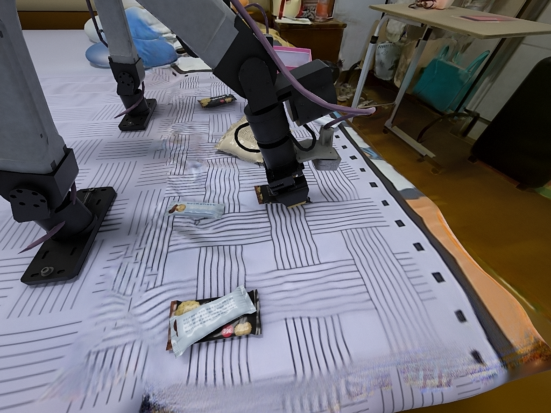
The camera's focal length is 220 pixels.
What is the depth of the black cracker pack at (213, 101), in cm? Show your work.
Physical size ≈ 12.2 cm
Endpoints: (200, 104), (235, 97)
Size in the image = √((235 − 200)² + (104 − 97)²) = 36 px
Distance from the camera = focal length × physical size / size in the image = 220 × 12.2 / 36 = 74.6 cm
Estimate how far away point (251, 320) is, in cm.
28.9
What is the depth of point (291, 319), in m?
0.301
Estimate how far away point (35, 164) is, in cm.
26.7
